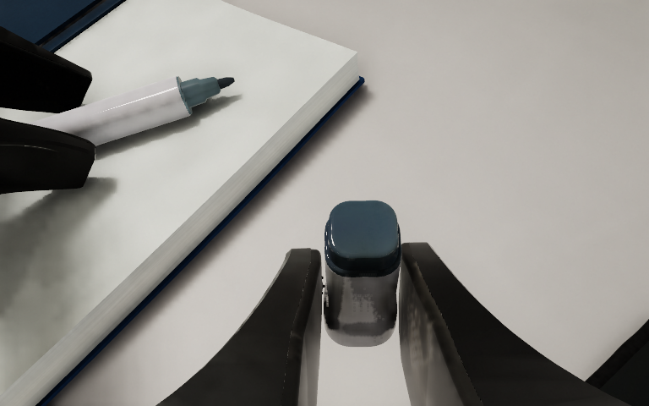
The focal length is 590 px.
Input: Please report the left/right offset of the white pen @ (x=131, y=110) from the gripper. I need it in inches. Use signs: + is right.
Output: -3.4
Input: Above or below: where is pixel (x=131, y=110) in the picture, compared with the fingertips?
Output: above
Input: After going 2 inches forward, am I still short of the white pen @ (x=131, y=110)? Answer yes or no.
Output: yes
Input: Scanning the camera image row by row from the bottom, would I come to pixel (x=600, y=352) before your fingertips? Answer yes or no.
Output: yes
